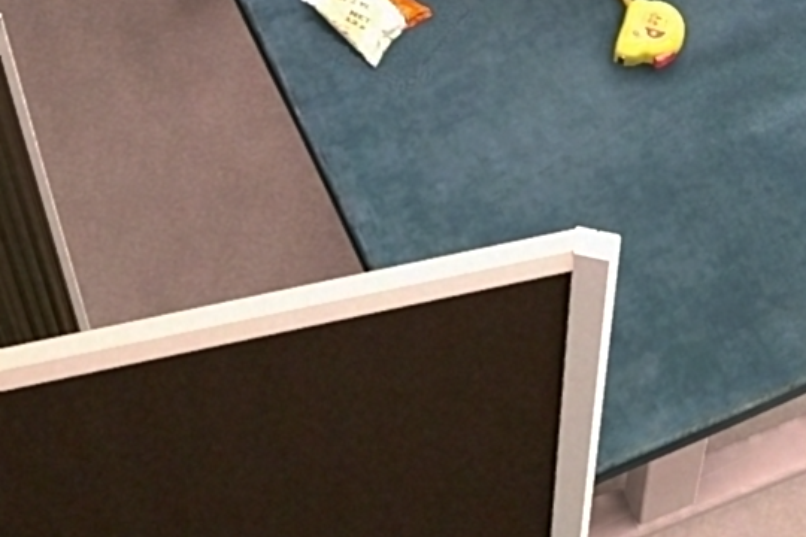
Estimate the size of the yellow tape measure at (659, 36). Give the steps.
Actual size: about 6.8 cm
Edges: (620, 29), (682, 41)
Size in pixels = sqrt((682 - 620)^2 + (41 - 29)^2) = 63 px
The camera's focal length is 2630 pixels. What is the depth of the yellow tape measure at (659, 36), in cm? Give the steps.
Distance from the camera = focal length * actual size / size in pixels = 2630 * 6.8 / 63 = 283.9 cm
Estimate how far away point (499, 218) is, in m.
2.75
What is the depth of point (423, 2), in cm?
288.9
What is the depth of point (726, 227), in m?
2.75
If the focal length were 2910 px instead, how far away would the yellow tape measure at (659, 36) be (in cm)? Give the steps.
Distance from the camera = focal length * actual size / size in pixels = 2910 * 6.8 / 63 = 314.1 cm
